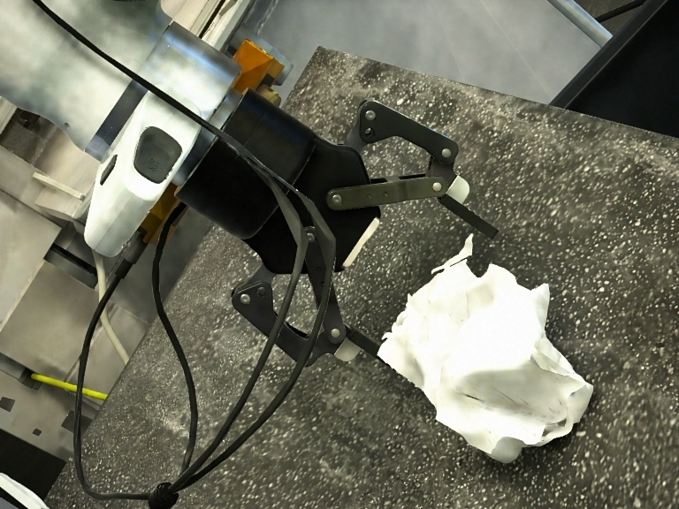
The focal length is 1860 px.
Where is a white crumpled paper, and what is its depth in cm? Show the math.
Pixel: (454, 353)
Edges: (427, 282), (568, 433)
Apparent span = √((568 − 427)² + (433 − 282)²) = 207 px
Physical span ≈ 11.8 cm
Depth = focal length × physical span / apparent span = 1860 × 11.8 / 207 = 106.0 cm
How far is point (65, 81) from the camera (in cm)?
98.6
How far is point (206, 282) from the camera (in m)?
1.34
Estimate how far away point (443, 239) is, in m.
1.17
